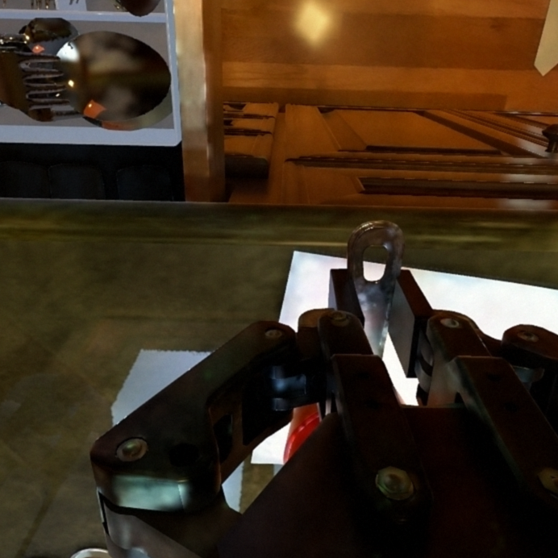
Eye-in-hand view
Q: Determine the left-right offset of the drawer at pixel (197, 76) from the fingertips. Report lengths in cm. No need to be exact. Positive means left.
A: +8
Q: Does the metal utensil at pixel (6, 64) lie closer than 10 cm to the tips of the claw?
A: nope
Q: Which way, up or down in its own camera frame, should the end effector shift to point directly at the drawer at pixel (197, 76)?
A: up
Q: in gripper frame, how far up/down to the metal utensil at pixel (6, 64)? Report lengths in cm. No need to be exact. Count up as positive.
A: +8
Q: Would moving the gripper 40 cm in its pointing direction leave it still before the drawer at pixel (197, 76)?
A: nope
